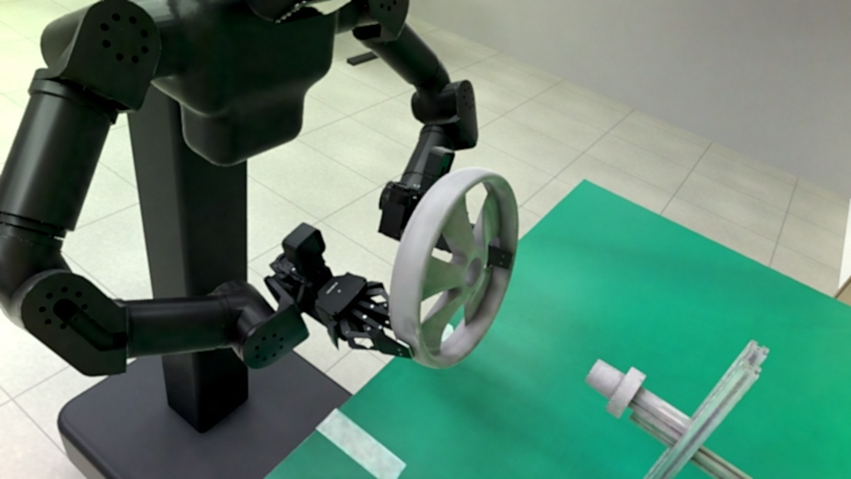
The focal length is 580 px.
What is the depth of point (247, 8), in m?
0.765
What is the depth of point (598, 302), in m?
1.306
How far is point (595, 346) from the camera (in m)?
1.195
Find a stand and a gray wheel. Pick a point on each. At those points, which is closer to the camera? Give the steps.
Stand: at (735, 384), depth: about 65.1 cm
Gray wheel: at (428, 275), depth: about 77.1 cm
Comparison: 65.1 < 77.1
Closer to the camera: stand
